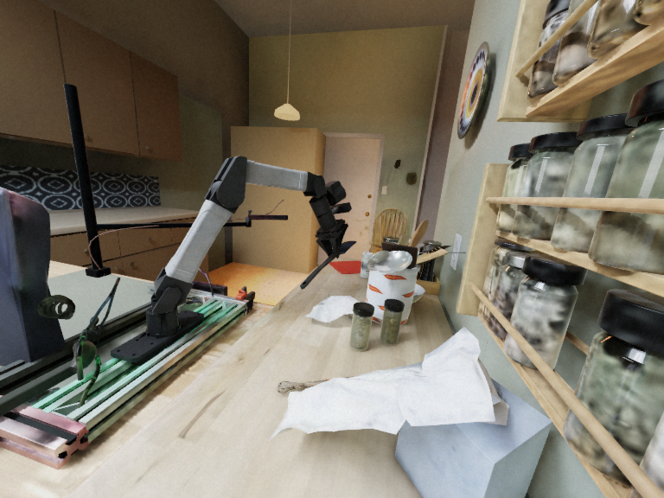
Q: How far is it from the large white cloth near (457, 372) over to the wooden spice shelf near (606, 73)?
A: 312 mm
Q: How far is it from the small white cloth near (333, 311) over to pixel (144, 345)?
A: 443 mm
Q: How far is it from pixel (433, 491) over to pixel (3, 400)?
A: 634 mm
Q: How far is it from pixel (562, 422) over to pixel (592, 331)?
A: 124 mm
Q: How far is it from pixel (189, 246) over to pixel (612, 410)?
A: 662 mm
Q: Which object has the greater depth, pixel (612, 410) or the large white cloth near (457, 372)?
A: The large white cloth near (457, 372)
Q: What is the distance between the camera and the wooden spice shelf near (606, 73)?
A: 210 mm
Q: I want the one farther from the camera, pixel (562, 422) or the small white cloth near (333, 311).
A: The small white cloth near (333, 311)
